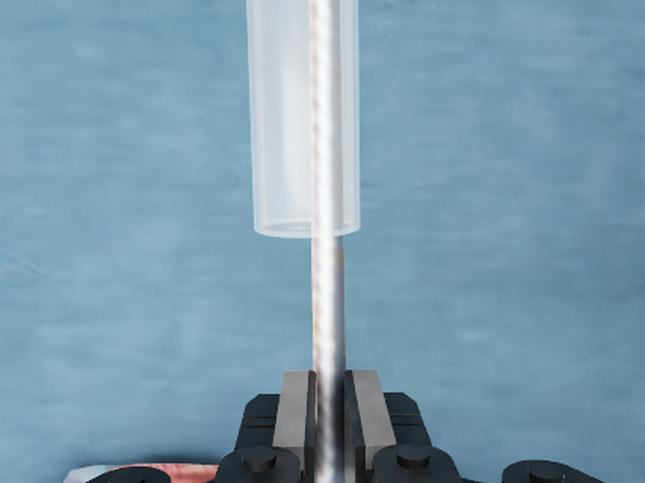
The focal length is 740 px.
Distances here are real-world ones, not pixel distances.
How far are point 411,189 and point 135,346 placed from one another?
11.9 centimetres

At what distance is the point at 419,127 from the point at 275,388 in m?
0.112

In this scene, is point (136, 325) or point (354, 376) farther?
point (136, 325)

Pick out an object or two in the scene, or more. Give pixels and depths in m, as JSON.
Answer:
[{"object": "clear tube", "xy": [287, 169], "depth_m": 0.135}]

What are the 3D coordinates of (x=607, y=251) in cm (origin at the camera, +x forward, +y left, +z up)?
(27.4, -10.6, -0.4)

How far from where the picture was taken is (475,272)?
0.903 feet

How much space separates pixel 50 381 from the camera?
28.2 cm

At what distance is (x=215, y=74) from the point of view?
261 mm

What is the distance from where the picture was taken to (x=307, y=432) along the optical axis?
0.122 metres

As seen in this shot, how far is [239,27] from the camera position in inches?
10.18

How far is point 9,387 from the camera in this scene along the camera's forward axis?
28.3 cm

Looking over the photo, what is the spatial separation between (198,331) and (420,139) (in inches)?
4.28

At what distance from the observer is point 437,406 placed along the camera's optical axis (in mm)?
285

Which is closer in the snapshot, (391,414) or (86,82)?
(391,414)

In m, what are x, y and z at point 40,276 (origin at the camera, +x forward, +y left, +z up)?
(0.275, 0.104, -0.013)

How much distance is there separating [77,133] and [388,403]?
17.3cm

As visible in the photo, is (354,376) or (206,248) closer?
(354,376)

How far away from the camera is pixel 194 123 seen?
0.868 ft
